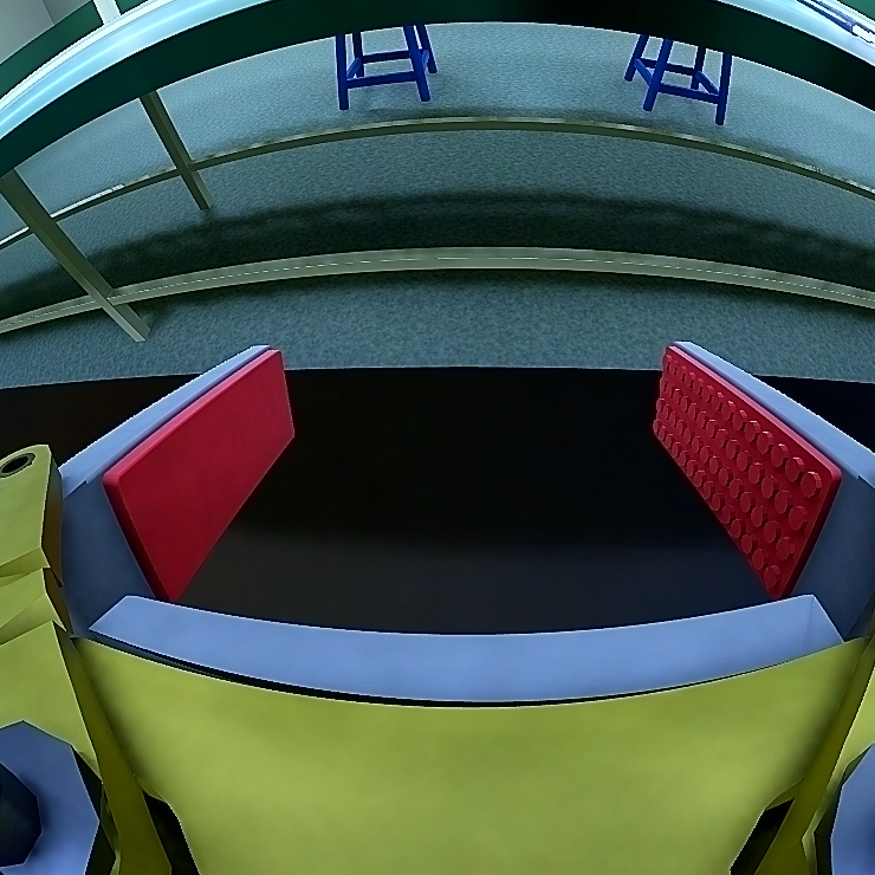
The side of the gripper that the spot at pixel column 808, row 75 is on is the right.
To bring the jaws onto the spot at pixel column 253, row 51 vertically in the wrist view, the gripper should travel 6 in up.
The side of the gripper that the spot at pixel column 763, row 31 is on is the right.
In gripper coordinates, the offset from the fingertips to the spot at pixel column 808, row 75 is 8 in right, 7 in up and 5 in forward.
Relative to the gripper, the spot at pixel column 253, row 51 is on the left.
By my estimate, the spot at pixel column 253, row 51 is 7 in from the camera.
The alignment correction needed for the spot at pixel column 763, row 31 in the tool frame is 7 in right and 7 in up.
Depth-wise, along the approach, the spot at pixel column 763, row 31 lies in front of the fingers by 5 in.
